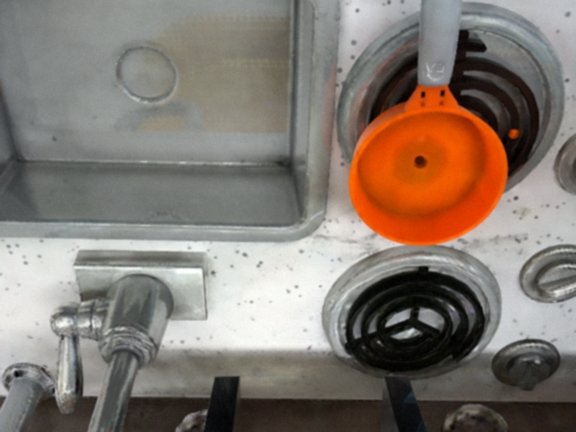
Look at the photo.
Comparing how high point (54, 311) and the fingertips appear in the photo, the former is higher.
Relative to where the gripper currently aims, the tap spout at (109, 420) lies 4.2 inches left and 4.0 inches down.
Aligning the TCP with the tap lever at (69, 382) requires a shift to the left.
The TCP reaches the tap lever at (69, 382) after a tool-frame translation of 6.0 inches left, 4.6 inches down and 7.9 inches forward.
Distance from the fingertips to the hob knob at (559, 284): 12.3 inches.
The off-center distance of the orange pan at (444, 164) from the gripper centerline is 3.4 inches right.
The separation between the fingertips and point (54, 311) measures 11.1 inches.
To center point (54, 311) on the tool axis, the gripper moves 6.4 inches left and 2.9 inches down.
